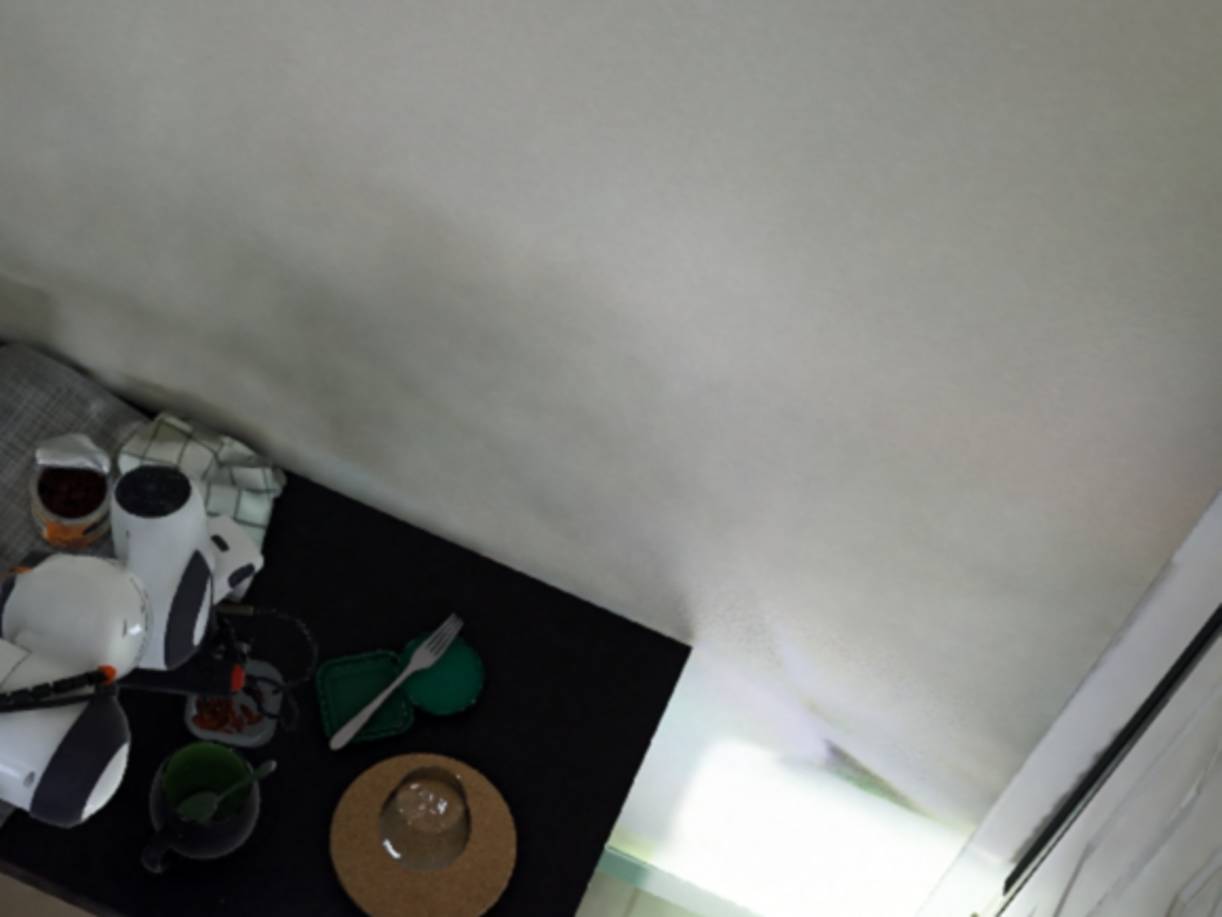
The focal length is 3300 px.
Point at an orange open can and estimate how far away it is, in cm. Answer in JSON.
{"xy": [76, 534], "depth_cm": 331.4}
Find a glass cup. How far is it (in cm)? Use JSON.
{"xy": [432, 818], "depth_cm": 324.2}
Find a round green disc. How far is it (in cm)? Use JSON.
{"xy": [435, 696], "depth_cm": 330.3}
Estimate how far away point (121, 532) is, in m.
2.97
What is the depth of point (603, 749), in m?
3.30
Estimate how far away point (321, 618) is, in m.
3.34
